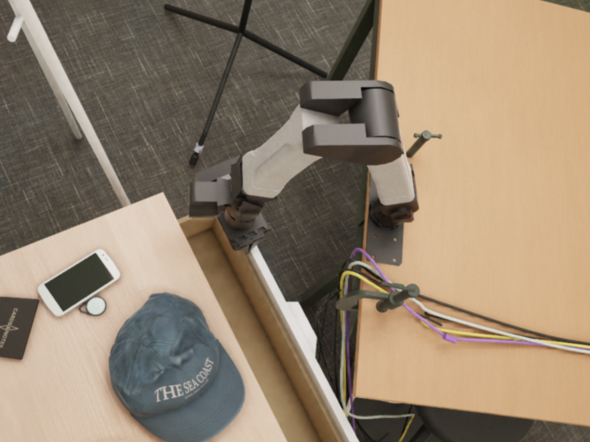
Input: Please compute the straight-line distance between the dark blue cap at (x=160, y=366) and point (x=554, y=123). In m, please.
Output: I get 0.945m.
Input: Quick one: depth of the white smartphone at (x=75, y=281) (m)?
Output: That's 1.002m.
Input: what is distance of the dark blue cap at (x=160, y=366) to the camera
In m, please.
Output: Looks like 0.920m.
